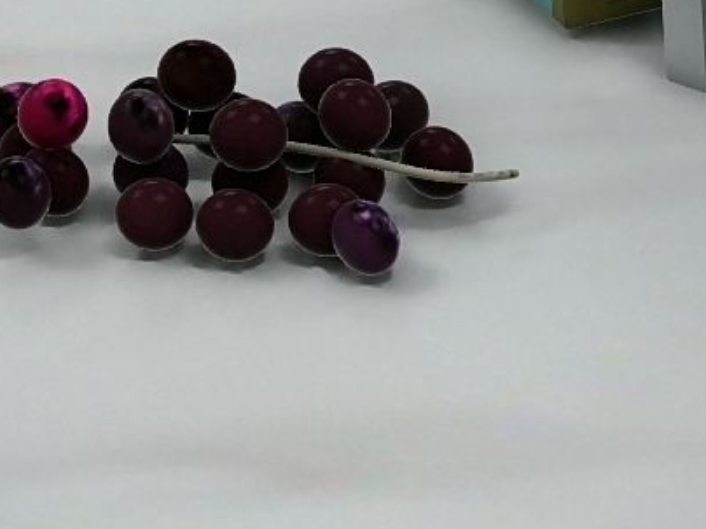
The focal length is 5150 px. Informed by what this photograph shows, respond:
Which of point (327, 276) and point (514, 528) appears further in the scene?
point (327, 276)

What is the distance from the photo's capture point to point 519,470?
124.5 cm

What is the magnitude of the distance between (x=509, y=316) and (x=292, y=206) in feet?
0.222

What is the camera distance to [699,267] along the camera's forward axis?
52.10 inches

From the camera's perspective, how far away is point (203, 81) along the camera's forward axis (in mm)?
1361

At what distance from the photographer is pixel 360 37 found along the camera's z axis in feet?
4.759

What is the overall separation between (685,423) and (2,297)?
19.2 centimetres

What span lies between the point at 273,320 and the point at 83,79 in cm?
15.1

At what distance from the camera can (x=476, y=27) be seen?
1.451 metres

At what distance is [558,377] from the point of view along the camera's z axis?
128.2 cm

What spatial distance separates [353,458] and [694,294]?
111mm

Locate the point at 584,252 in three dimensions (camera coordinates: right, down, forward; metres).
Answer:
(0.060, -0.003, 1.335)

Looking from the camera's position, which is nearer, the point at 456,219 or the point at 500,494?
the point at 500,494

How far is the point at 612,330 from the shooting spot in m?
1.299

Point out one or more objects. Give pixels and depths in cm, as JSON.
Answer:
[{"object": "dark red grapes", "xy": [257, 171], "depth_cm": 135.1}]

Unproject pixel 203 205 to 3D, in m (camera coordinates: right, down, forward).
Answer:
(-0.039, -0.015, 1.338)

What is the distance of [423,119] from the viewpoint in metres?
1.383

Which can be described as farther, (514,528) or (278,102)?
(278,102)
